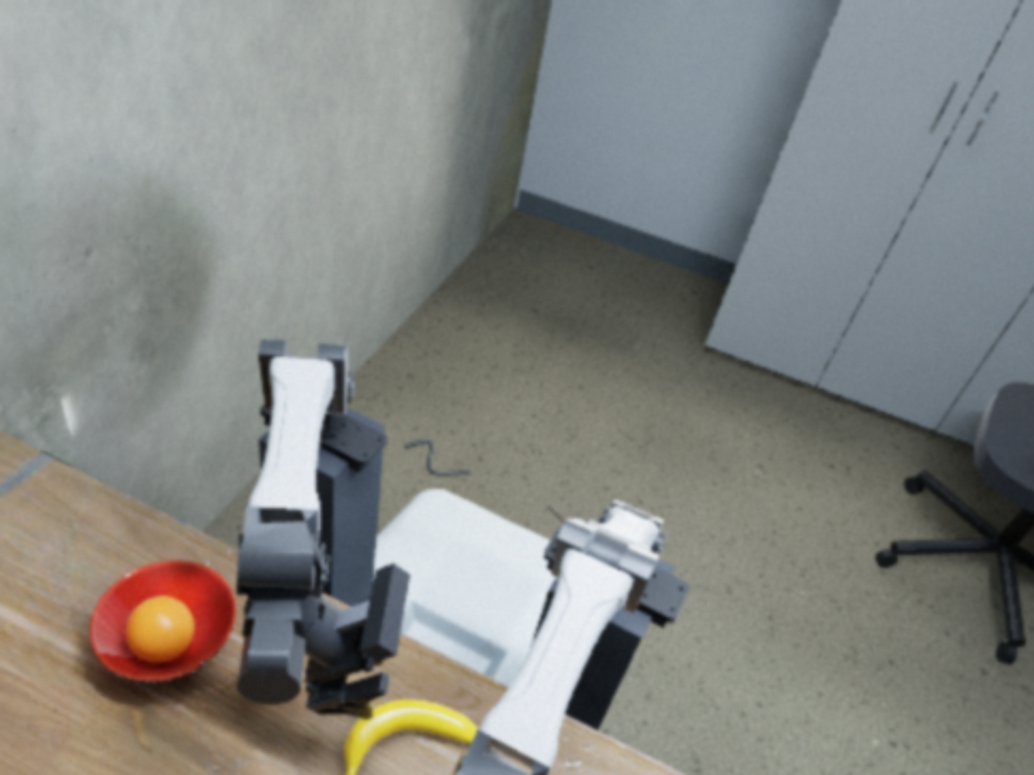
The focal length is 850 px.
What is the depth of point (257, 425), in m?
2.28
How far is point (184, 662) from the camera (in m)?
1.02
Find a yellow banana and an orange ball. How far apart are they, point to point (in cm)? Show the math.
Yellow banana: at (392, 722), depth ≈ 97.9 cm
Orange ball: at (165, 630), depth ≈ 97.9 cm
Offset across the image ≈ 28.0 cm
Depth offset = 97.9 - 97.9 = 0.0 cm
Straight-line distance = √(offset across the image² + depth offset²) = √(28.0² + 0.0²) = 28.0 cm
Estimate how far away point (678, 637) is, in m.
2.18
